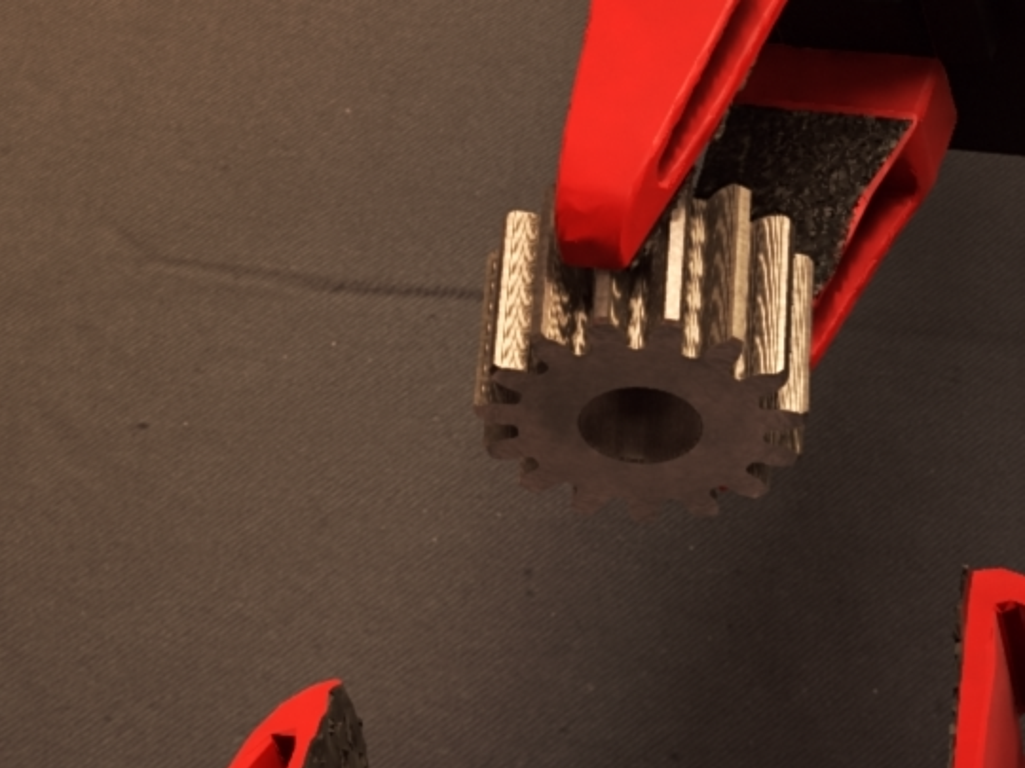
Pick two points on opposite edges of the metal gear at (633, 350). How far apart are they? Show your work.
Physical span ~ 4.2 cm
Edges: (480, 345), (810, 357)
Span in the image = sqrt((810 - 480)**2 + (357 - 345)**2) = 330 px
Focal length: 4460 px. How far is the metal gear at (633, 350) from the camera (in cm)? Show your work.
Depth = focal length * physical span / span in the image = 4460 * 4.2 / 330 = 56.8 cm
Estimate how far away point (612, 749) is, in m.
0.764
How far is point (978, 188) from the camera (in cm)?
86.7
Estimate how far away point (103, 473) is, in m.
0.823
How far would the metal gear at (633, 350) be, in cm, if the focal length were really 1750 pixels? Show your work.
Depth = focal length * physical span / span in the image = 1750 * 4.2 / 330 = 22.3 cm
